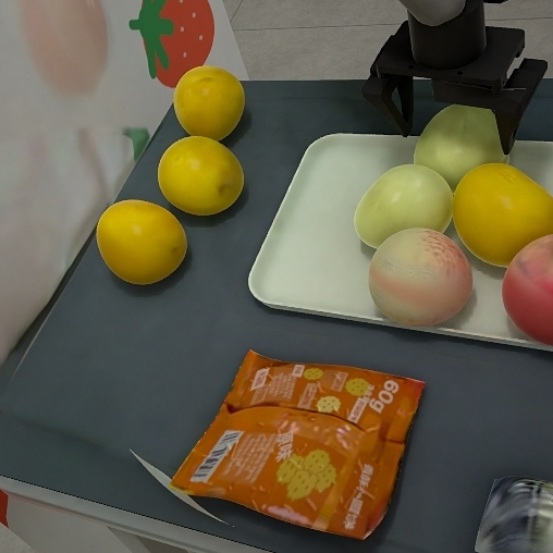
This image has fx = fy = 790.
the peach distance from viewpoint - 59.7 centimetres
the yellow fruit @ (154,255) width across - 8.5 centimetres
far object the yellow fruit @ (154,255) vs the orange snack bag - The yellow fruit
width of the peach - 7.9 centimetres
